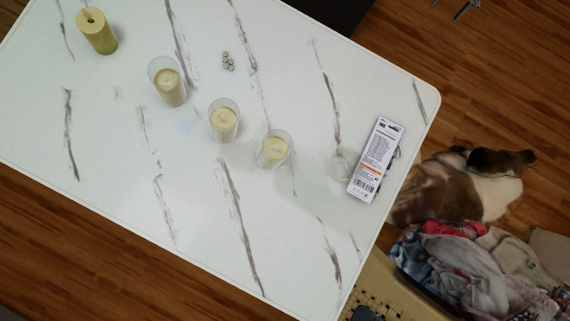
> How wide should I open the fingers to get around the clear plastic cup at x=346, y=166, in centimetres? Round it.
Roughly 7 centimetres
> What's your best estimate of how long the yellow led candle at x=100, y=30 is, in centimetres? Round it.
Roughly 10 centimetres
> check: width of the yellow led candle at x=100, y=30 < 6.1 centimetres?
Yep
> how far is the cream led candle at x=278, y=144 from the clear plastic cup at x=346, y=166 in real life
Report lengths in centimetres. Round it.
Roughly 16 centimetres
